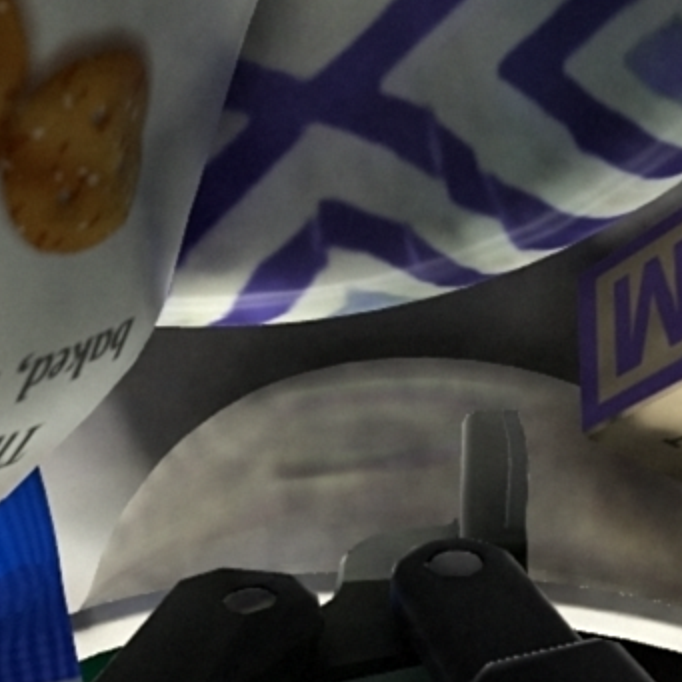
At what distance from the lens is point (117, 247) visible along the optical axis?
0.415 feet

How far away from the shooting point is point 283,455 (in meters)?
0.204

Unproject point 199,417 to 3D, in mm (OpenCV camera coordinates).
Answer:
(-26, 14, 253)

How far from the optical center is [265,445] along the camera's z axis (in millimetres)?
208

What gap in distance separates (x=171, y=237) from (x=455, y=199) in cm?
3.0

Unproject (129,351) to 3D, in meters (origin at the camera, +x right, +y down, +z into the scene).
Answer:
(-0.022, 0.001, 0.141)

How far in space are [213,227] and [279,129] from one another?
1.3 centimetres

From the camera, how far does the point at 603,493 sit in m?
0.199

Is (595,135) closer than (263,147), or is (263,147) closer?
(595,135)

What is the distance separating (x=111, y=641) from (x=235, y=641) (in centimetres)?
8.3

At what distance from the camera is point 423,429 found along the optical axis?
20.2 centimetres

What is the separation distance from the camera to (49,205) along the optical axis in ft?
0.378

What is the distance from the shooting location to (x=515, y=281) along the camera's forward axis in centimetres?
21.1

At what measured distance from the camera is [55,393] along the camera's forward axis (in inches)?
5.22

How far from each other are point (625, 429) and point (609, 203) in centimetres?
5.8
